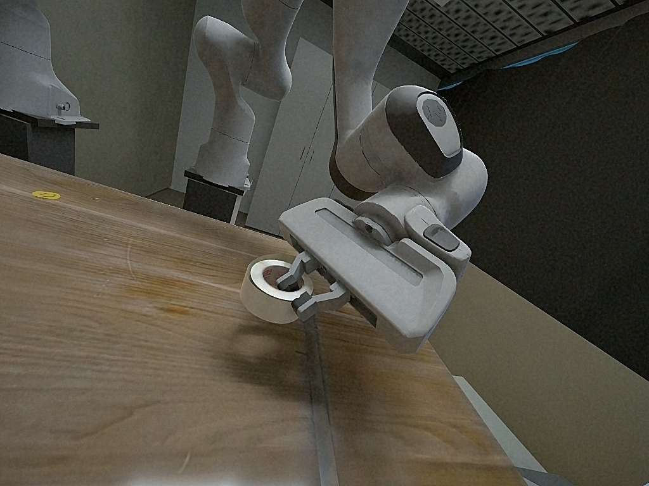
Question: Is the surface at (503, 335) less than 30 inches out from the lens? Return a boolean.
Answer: False

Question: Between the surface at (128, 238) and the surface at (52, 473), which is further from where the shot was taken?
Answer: The surface at (128, 238).

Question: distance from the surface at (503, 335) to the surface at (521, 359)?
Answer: 5.1 inches.

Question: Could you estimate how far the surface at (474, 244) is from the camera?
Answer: 63.8 inches.

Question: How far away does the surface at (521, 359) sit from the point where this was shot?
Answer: 45.2 inches.

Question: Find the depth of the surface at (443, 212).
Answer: 9.5 inches.

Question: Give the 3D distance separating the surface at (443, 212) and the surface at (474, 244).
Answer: 66.3 inches.

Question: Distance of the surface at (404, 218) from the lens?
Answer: 8.4 inches.

